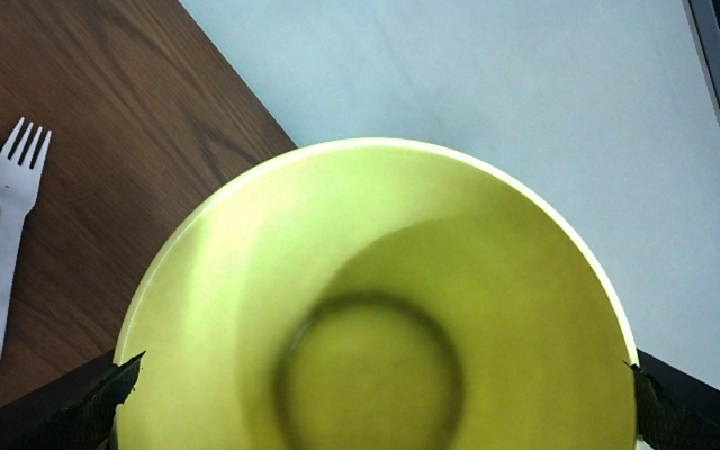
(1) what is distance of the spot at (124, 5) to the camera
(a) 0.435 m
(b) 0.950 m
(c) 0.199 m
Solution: (a)
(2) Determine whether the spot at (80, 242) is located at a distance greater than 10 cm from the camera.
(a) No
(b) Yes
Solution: (b)
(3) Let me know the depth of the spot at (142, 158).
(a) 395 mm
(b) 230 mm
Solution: (a)
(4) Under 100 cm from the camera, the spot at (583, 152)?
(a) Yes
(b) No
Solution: (a)
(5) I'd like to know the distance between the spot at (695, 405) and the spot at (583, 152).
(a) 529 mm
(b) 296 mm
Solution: (a)
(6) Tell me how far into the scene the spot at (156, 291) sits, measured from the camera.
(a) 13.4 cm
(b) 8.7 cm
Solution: (b)
